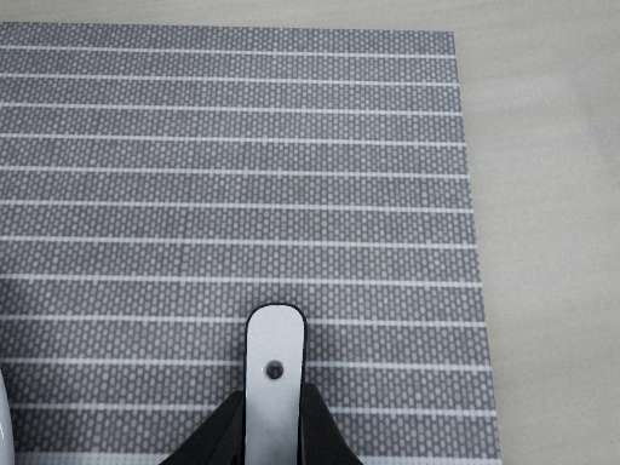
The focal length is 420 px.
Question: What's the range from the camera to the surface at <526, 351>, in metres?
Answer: 0.131 m or so.

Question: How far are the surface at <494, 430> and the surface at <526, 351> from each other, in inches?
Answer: Looks like 1.0 in.

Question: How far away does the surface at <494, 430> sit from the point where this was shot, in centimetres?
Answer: About 12.2 cm.

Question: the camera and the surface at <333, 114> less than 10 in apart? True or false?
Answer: True

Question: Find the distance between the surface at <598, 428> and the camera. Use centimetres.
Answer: Close to 12.5 cm.

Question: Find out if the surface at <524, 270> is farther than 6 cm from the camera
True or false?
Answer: True

